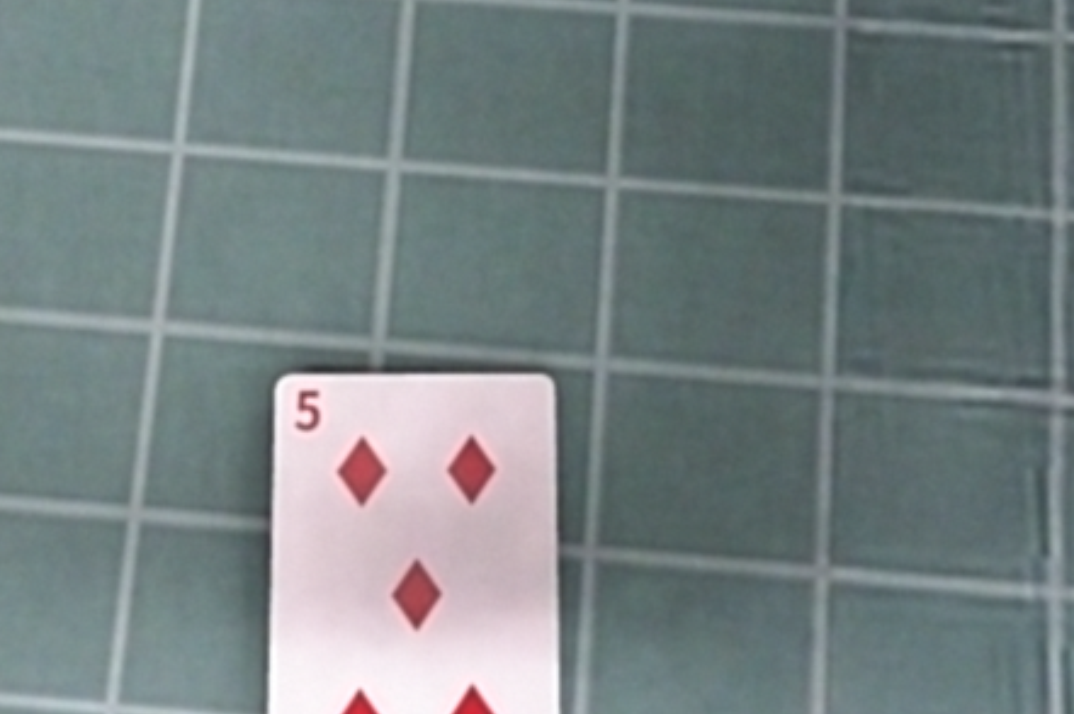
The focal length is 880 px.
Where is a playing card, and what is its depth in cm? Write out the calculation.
Position in the image: (419, 698)
Edge pixels: (269, 604), (558, 604)
Span in the image = 558 − 269 = 289 px
Real span ≈ 5.7 cm
Depth = focal length × real span / span in the image = 880 × 5.7 / 289 = 17.4 cm
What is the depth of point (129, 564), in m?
0.18
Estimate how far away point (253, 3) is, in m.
0.19
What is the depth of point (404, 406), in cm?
17.8
